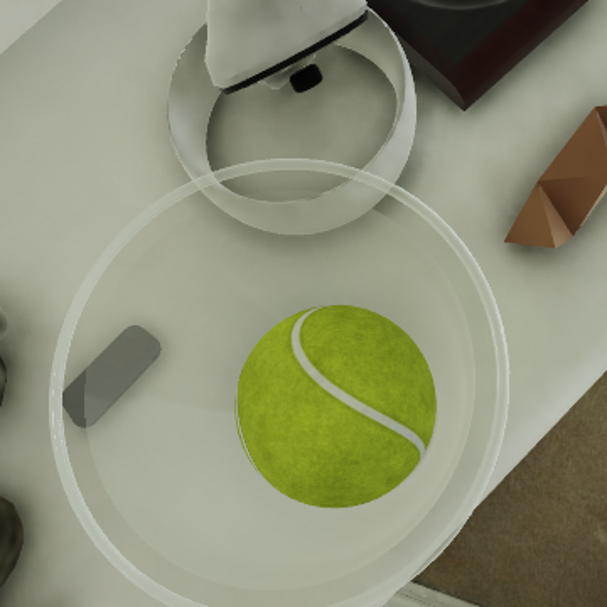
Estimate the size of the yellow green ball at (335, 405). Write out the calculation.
True size ≈ 5.7 cm
Opposite edges: (335, 305), (335, 507)
Size in pixels = 507 − 305 = 202 px
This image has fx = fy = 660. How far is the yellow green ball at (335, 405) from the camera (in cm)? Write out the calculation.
Distance = focal length × true size / size in pixels = 660 × 5.7 / 202 = 18.6 cm
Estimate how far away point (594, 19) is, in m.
0.27
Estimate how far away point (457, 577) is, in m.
1.34
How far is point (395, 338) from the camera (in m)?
0.19
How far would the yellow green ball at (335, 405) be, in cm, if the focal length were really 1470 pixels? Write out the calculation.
Distance = focal length × true size / size in pixels = 1470 × 5.7 / 202 = 41.5 cm
